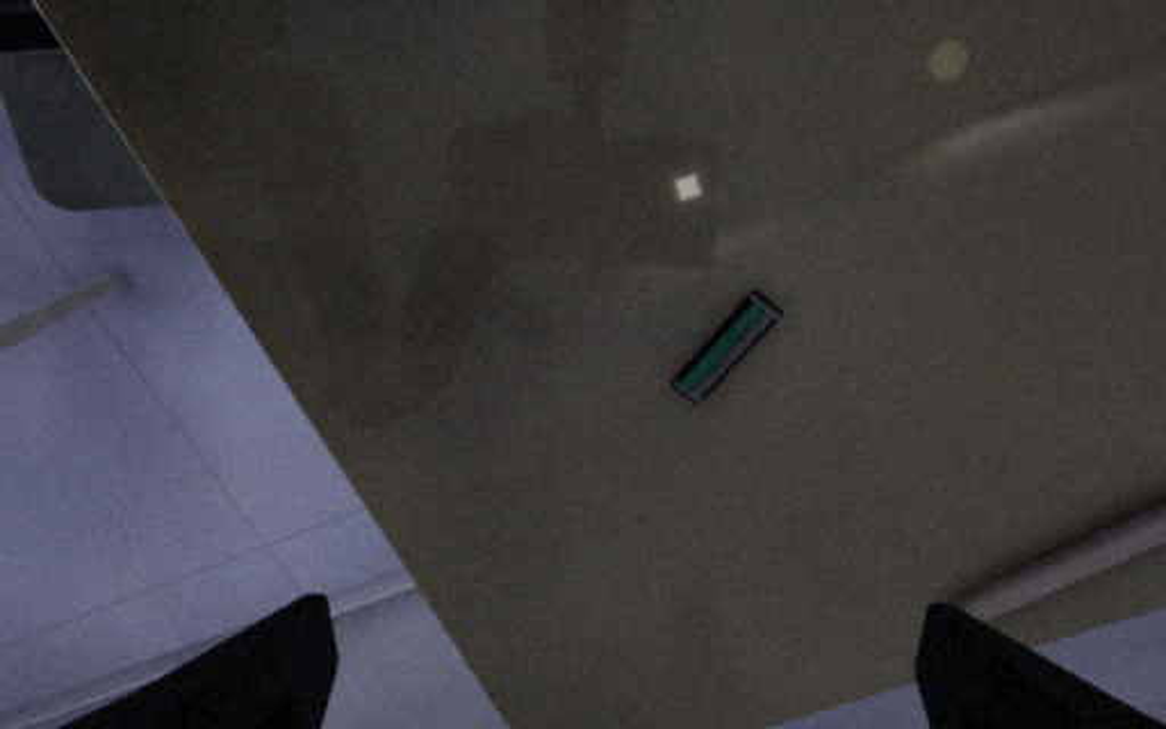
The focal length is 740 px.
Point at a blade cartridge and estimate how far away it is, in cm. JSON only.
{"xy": [718, 356], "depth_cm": 22.1}
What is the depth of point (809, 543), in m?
0.252
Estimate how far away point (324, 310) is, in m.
0.220
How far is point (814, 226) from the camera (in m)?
0.209
